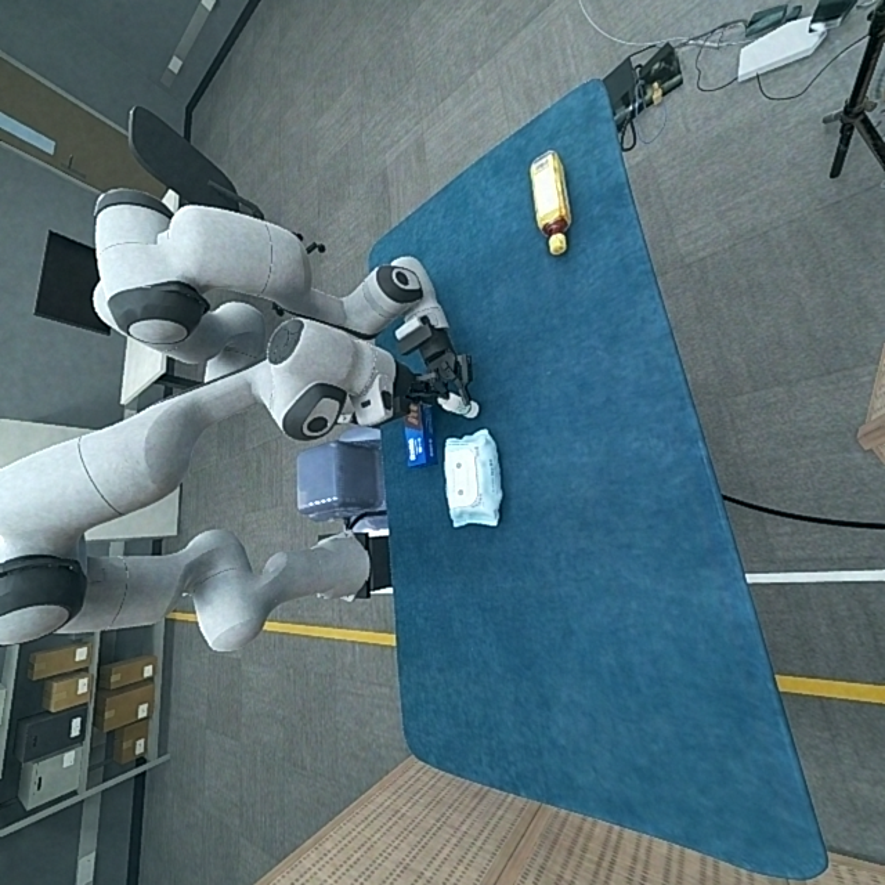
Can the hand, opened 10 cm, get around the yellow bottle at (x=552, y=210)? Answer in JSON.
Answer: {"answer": true}
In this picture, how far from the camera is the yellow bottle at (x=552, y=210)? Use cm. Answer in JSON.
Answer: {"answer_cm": 75.6}
